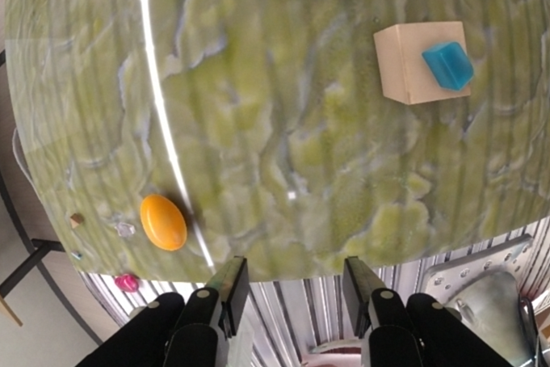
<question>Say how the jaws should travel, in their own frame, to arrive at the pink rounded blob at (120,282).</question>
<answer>273 mm to the left; 161 mm down; 167 mm forward</answer>
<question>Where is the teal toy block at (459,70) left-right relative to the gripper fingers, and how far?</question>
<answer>108 mm to the right</answer>
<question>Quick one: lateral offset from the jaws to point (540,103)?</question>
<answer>323 mm to the right</answer>
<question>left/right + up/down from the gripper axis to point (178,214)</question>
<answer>128 mm to the left; 24 mm down</answer>
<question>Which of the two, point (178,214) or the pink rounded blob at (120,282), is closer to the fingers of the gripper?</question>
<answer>point (178,214)</answer>
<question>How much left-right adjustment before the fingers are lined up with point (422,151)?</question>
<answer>134 mm to the right</answer>
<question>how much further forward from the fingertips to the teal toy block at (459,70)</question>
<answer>37 mm</answer>
